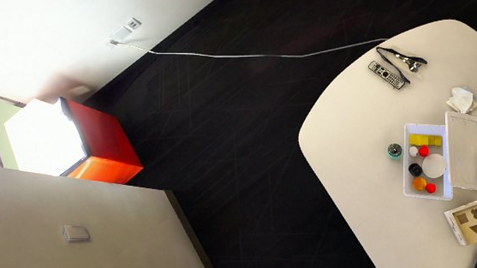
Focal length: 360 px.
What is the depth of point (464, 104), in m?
1.715
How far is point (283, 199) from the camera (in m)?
2.599
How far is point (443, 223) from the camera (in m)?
1.611
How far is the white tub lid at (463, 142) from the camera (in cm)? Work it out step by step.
Real span ≈ 34.0 cm
Edges: (462, 113), (467, 189)
Span in pixels = √((467 − 462)² + (189 − 113)²) = 76 px
Depth = focal length × real span ÷ span in pixels = 360 × 34.0 ÷ 76 = 161.1 cm
